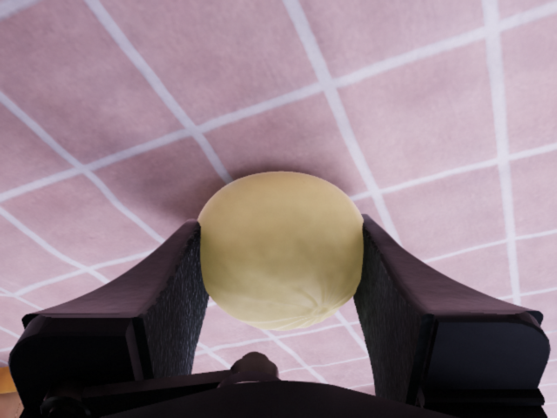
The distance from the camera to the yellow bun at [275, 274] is 13 centimeters.
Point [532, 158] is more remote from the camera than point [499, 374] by 5 centimeters.
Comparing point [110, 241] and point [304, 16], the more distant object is point [110, 241].
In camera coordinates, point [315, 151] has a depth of 14 centimeters.
